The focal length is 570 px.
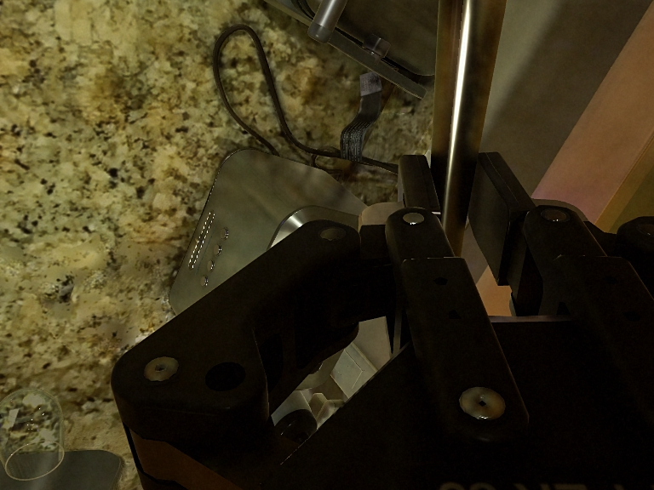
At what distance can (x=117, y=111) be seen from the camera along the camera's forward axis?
0.648 metres

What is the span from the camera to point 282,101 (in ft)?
2.467

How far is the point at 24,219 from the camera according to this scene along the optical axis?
0.654m

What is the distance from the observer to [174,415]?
8.0cm

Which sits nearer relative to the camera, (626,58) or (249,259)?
(626,58)

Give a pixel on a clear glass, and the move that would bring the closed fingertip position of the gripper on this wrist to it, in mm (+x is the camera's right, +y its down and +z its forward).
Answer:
[29, 424], offset (-403, 241, 536)

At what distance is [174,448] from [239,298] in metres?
0.027

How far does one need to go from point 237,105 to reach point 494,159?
0.608 metres

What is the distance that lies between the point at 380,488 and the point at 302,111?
0.739m

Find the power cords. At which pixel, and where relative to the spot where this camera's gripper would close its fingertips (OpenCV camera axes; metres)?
[262, 54], offset (-0.114, -0.217, 0.530)

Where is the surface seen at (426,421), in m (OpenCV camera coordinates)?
(0.014, 0.024, 0.078)

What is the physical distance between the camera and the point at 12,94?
584 millimetres

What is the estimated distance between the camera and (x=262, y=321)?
0.322 ft

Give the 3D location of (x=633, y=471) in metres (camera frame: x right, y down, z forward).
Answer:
(0.037, 0.028, 0.069)

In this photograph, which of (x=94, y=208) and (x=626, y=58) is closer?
(x=626, y=58)

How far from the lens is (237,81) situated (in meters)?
0.705

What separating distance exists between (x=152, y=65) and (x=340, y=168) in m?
0.320

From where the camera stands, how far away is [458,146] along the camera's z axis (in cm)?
14.8

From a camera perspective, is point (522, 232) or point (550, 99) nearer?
point (522, 232)
